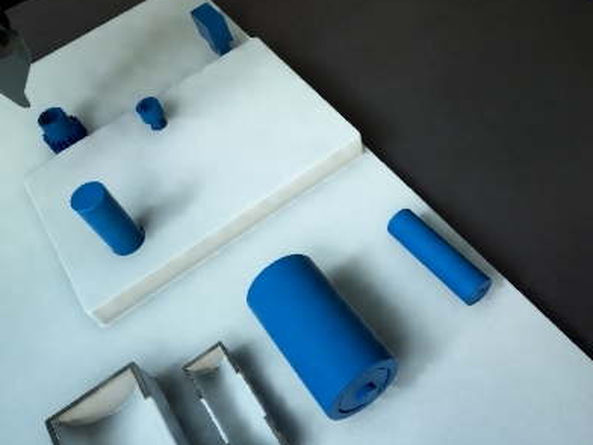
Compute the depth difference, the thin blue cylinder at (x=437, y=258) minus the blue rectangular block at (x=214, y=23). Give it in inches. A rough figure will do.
Just about -4 inches.
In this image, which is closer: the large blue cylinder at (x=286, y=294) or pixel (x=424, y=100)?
The large blue cylinder at (x=286, y=294).
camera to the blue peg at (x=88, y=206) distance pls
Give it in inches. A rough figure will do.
I'd say 10 inches.
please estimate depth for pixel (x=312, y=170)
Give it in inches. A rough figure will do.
Roughly 11 inches.
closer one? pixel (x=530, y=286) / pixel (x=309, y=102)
Pixel (x=530, y=286) is closer.
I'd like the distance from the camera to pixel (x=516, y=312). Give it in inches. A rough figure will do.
9 inches or so.
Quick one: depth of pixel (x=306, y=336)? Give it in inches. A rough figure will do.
Roughly 8 inches from the viewpoint.
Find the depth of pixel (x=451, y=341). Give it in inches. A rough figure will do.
Looks like 9 inches.
